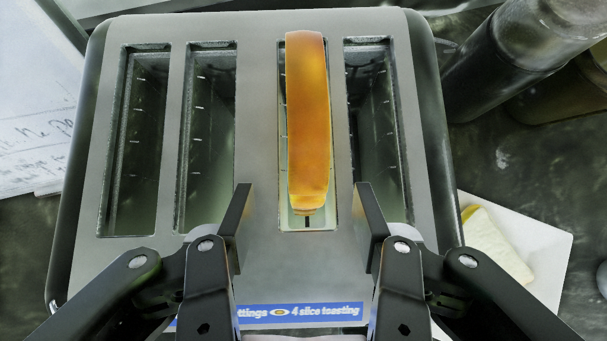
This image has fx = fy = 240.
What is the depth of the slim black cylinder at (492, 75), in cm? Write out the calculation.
Real span ≈ 8.3 cm
Edges: (460, 45), (513, 95)
Span in pixels = sqrt((513 - 460)^2 + (95 - 45)^2) = 73 px
Distance from the camera = focal length * real span / span in pixels = 240 * 8.3 / 73 = 27.3 cm
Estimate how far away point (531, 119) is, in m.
0.34
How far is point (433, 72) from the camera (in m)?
0.18
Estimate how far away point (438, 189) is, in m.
0.16
